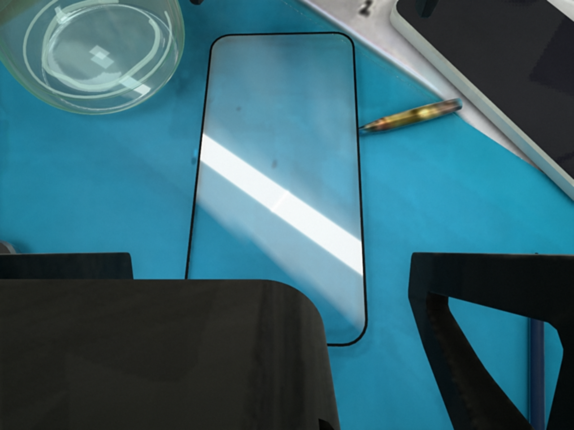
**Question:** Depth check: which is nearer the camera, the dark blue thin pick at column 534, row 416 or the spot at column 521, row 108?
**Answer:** The dark blue thin pick at column 534, row 416 sits closer.

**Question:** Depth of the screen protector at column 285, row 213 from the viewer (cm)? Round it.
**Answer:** The depth is 17cm.

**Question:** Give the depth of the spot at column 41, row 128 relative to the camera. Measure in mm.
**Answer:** Its depth is about 185mm.

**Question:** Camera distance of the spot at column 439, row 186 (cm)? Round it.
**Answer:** Approximately 18cm.

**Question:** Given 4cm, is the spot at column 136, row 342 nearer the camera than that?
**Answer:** yes

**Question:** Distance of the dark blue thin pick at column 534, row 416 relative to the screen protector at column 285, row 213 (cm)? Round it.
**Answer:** Close to 12cm.

